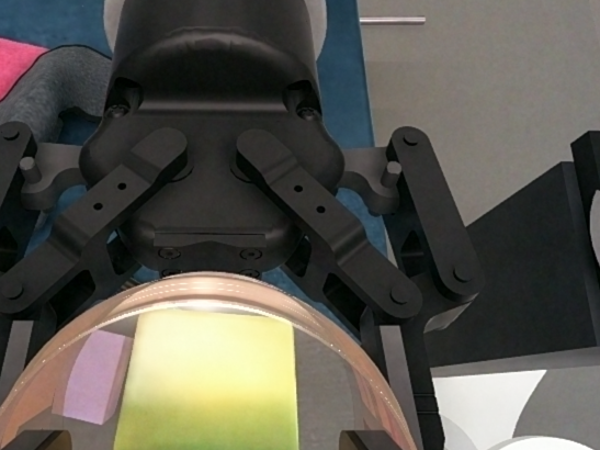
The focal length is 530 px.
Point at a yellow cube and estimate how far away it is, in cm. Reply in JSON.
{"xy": [191, 438], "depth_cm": 10.1}
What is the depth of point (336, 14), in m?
0.443
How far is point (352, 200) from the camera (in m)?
0.391
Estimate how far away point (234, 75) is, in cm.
16.3
